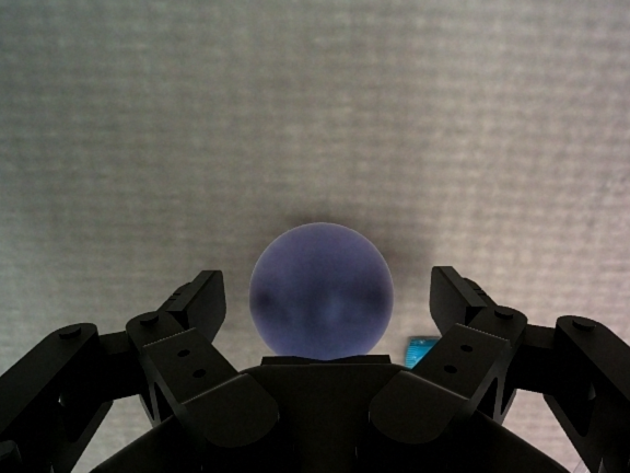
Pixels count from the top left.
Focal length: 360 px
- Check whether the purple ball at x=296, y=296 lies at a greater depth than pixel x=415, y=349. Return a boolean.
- false
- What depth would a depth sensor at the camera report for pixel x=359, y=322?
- roughly 13.1 cm
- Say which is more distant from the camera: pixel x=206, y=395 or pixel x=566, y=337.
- pixel x=566, y=337
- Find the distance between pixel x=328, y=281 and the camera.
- roughly 12.9 cm
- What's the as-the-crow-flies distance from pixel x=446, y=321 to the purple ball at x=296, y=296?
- roughly 5.4 cm
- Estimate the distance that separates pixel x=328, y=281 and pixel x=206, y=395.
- roughly 7.2 cm
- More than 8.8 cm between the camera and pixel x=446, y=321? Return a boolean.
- true
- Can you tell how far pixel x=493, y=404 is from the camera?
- roughly 8.0 cm
